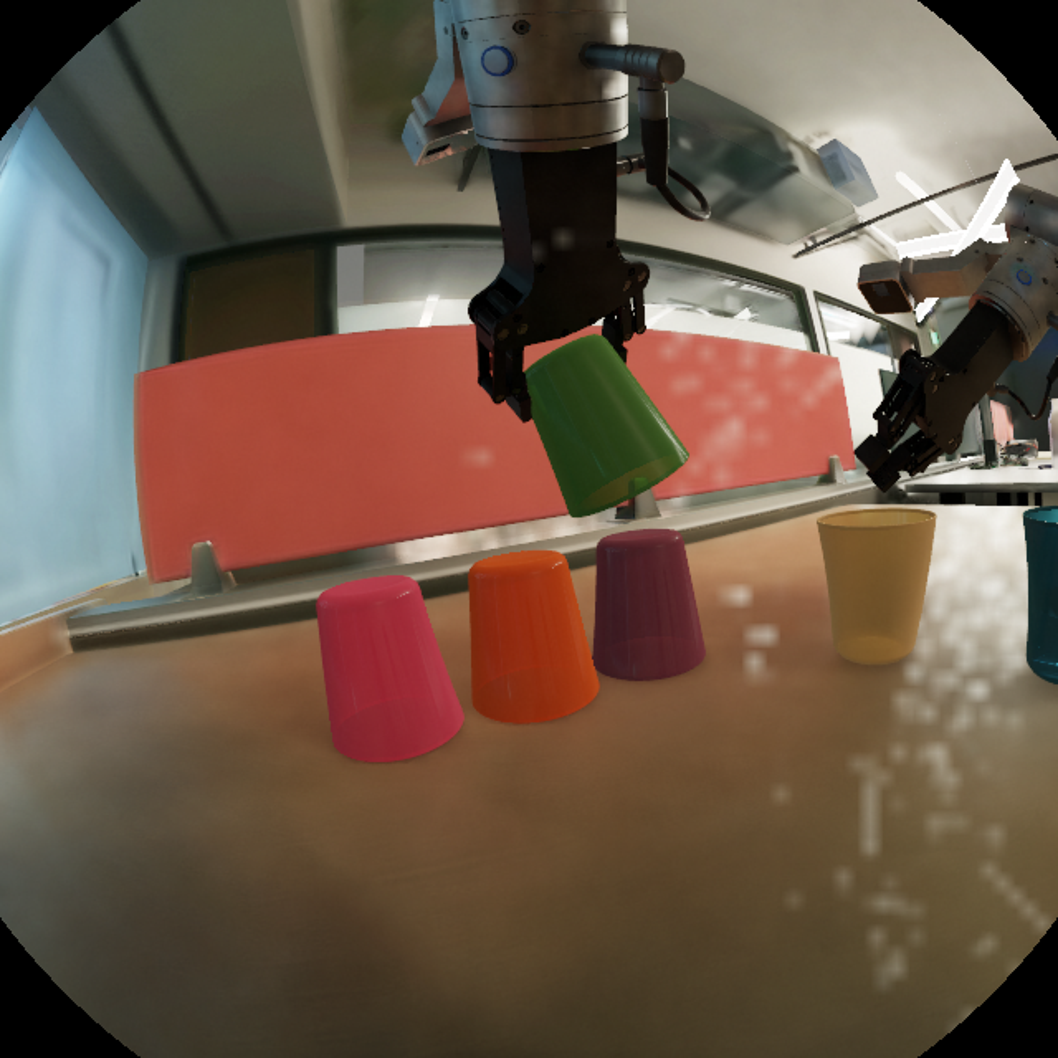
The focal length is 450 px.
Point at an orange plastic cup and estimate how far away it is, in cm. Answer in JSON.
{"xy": [543, 663], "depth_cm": 23.1}
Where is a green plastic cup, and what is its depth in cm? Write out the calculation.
Position in the image: (627, 430)
Opposite edges: (560, 346), (635, 495)
Apparent span = √((635 - 560)² + (495 - 346)²) = 167 px
Physical span ≈ 8.5 cm
Distance = focal length × physical span / apparent span = 450 × 8.5 / 167 = 22.9 cm
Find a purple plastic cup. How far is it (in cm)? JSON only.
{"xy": [642, 640], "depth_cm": 26.0}
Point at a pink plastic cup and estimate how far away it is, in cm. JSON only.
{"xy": [377, 663], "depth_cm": 20.3}
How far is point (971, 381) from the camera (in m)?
0.175
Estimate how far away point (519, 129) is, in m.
0.105
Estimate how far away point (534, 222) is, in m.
0.144
